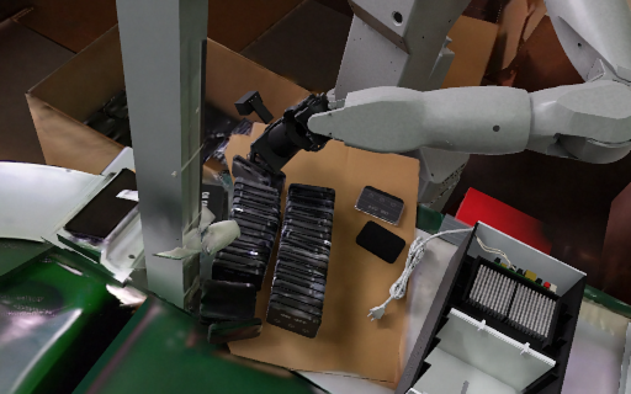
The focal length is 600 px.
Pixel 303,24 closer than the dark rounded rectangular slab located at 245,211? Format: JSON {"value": false}
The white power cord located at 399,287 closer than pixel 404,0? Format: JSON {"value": true}
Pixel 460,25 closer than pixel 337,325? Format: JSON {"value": false}
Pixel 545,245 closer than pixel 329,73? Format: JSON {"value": true}
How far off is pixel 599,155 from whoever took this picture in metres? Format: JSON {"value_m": 0.89}
